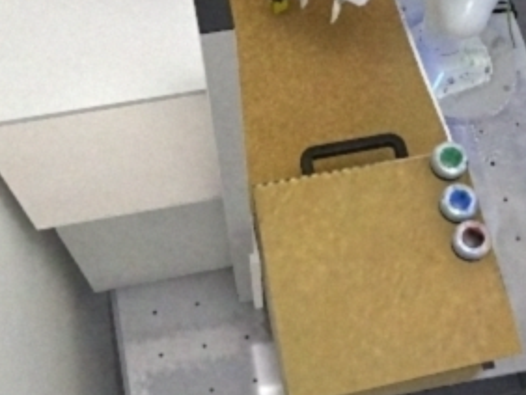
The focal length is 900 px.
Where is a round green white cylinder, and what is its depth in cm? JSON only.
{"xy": [457, 172], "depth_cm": 170.0}
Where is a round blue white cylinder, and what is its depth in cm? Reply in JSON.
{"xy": [456, 213], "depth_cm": 166.2}
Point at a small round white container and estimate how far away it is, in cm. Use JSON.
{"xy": [463, 250], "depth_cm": 163.2}
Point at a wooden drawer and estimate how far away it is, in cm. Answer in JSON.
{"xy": [400, 148], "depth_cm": 181.9}
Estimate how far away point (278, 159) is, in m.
1.969
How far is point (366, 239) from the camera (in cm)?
167.2
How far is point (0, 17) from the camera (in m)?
1.365
